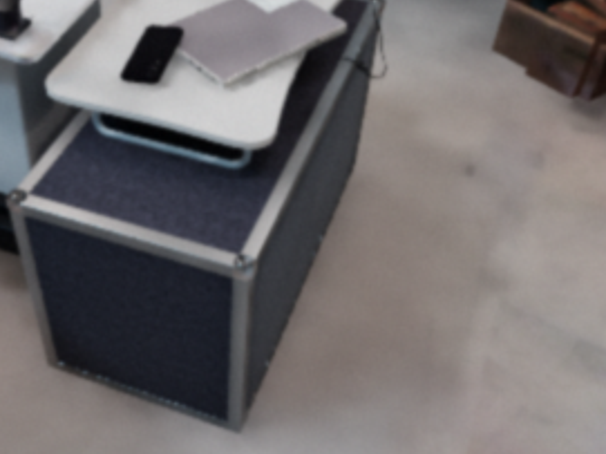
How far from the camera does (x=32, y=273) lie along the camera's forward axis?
5.279 ft

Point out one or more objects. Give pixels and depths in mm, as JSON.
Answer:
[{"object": "black phone", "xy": [135, 70], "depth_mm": 1526}, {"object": "laptop", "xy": [258, 34], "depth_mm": 1631}]

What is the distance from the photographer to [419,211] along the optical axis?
2.352 meters

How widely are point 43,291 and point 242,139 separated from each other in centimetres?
57.2

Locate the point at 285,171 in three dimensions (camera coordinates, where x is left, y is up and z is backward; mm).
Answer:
(40, 108, -1590)

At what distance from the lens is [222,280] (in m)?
1.437

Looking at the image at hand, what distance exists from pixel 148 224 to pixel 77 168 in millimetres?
217

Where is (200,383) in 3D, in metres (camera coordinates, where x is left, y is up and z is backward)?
(0.222, -0.336, -1.692)

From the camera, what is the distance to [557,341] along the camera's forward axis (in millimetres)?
2062

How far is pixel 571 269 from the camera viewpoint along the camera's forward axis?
2240 millimetres

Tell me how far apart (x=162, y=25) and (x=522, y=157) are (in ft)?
4.418

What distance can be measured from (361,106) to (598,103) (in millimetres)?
956

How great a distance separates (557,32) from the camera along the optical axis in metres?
2.702

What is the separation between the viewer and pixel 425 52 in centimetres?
293.5

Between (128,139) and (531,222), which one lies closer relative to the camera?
(128,139)

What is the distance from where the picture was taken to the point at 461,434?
184.2cm
